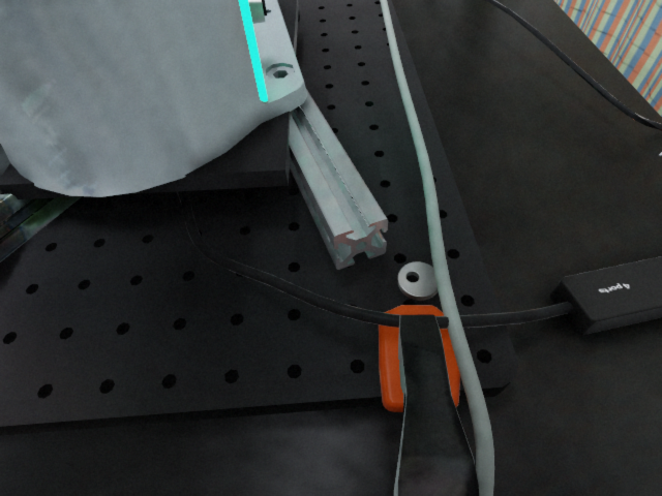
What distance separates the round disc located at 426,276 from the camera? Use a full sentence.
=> Measured from the camera, the round disc located at 426,276 is 18.0 centimetres away.
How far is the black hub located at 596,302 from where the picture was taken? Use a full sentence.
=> Measured from the camera, the black hub located at 596,302 is 16.8 centimetres away.
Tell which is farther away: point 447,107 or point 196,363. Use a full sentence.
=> Between point 447,107 and point 196,363, the more distant from the lens is point 447,107.
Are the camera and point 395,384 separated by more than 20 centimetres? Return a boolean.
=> False
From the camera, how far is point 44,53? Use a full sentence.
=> Point 44,53 has a depth from the camera of 14.5 centimetres.
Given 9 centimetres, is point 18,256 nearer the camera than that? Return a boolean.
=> False
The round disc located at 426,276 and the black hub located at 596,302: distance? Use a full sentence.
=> The estimated distance from the black hub located at 596,302 to the round disc located at 426,276 is 7.0 centimetres.
